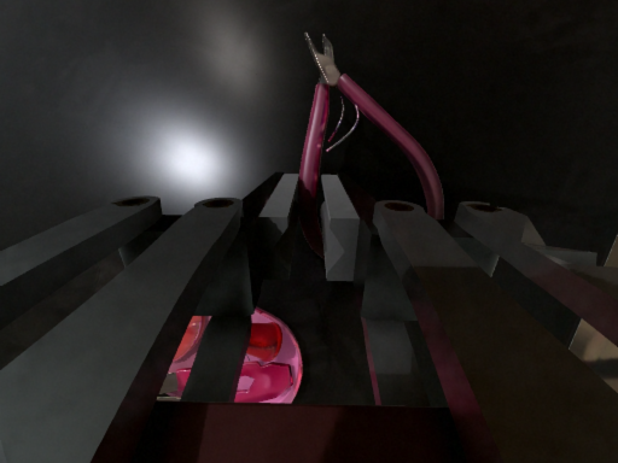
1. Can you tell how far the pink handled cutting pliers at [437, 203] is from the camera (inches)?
4.5
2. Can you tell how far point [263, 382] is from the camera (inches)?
5.4
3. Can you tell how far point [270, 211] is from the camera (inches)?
2.5
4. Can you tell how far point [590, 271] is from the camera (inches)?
1.1
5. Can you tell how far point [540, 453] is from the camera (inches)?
0.5
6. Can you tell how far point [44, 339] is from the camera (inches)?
0.7
